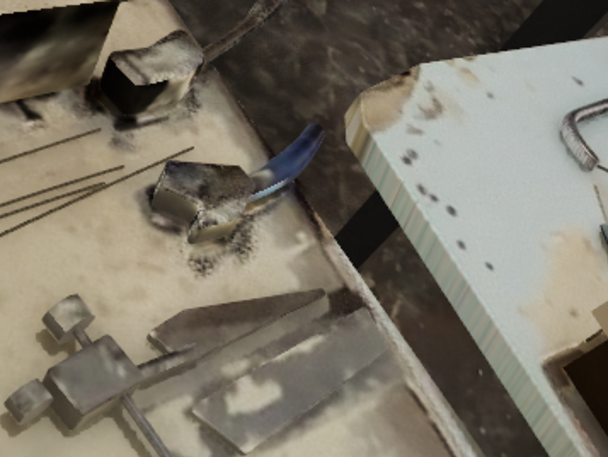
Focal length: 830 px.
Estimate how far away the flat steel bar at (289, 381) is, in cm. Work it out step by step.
True size ≈ 2.4 cm
Edge pixels: (275, 357), (306, 410)
Size in pixels = √((306 − 275)² + (410 − 357)²) = 61 px
Distance from the camera = focal length × true size / size in pixels = 830 × 2.4 / 61 = 32.7 cm
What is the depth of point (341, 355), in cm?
34.9
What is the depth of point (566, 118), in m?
0.43
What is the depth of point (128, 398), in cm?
28.7
